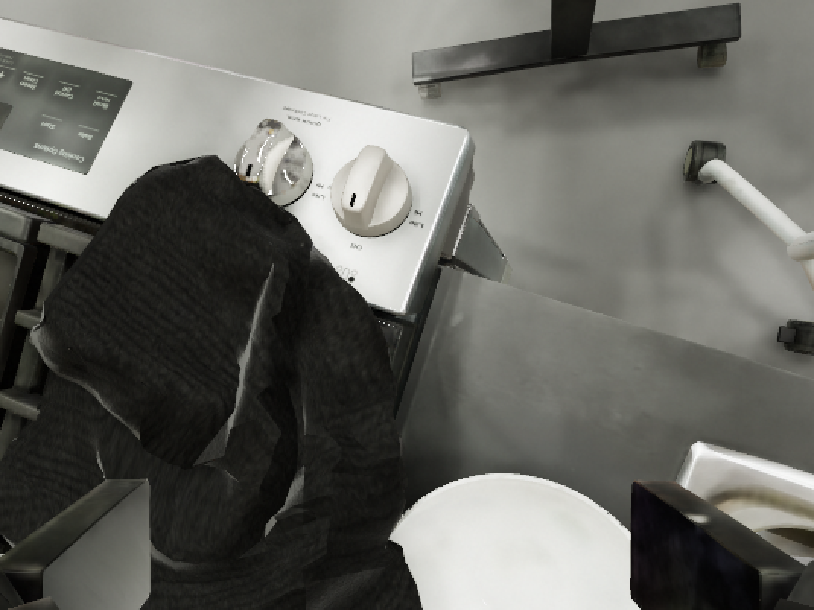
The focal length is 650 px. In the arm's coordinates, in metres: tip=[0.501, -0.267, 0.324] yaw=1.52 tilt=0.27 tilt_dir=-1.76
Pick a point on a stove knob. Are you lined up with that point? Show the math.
Stove knob: pixel (285, 180)
Going straight down, the gripper lands at: (502, 361)
Offset right in the picture: about -0.130 m
Offset up in the picture: about 0.120 m
Picture right, in the arm's axes = (cos(yaw), sin(yaw)) = (cos(1.52), sin(1.52)) = (0.051, 0.999)
Picture up, in the arm's axes = (-sin(yaw), cos(yaw)) = (-0.999, 0.051)
Move = offset right * picture right + offset up * picture up = -0.130 * (0.051, 0.999) + 0.120 * (-0.999, 0.051) = (-0.127, -0.124) m
Target = tip + move = (0.501, -0.267) + (-0.127, -0.124) = (0.374, -0.391) m
Length of the move = sqrt((-0.127)^2 + (-0.124)^2) = 0.177 m
Lined up (within 0.02 m)? 0.177 >= 0.02, so no
